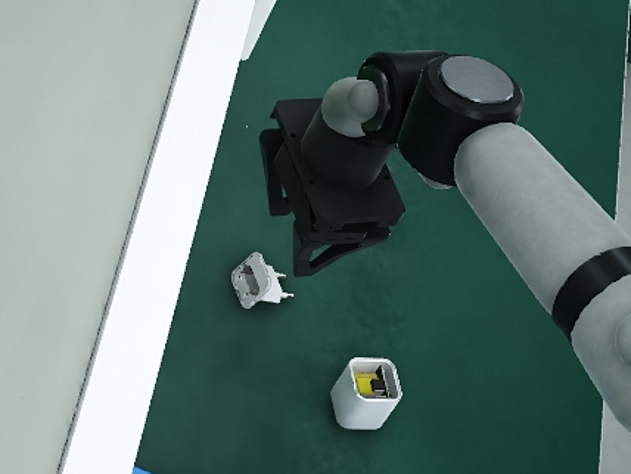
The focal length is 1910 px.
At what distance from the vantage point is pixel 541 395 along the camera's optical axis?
1.436 m

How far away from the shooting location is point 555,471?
139.6cm

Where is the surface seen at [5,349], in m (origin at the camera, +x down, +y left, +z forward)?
(0.044, 0.122, 0.747)

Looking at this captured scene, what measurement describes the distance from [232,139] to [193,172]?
65.8cm

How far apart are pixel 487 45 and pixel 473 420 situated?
395 mm

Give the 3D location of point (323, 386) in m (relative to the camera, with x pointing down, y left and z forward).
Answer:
(0.107, -0.006, 1.369)

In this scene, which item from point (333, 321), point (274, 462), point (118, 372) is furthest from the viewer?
point (333, 321)

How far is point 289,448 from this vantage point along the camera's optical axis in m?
1.326

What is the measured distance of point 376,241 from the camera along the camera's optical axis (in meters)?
1.302

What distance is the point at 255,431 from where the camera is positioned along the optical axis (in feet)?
4.343

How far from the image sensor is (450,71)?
3.715 feet

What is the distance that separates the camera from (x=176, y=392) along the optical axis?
1320mm

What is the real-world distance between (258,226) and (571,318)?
17.42 inches

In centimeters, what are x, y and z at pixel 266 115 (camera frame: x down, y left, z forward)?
(-9.6, 3.9, 151.1)

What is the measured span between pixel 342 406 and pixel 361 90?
266mm

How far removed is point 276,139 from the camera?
4.331 feet

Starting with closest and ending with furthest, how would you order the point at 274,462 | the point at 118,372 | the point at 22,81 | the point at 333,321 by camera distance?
the point at 118,372 → the point at 22,81 → the point at 274,462 → the point at 333,321

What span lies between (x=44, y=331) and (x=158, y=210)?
3.17 inches

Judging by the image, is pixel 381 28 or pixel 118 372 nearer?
pixel 118 372

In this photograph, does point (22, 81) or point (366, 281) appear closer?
point (22, 81)

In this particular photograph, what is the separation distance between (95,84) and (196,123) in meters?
0.049

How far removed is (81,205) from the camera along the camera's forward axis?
0.804 m

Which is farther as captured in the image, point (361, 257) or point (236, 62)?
point (361, 257)
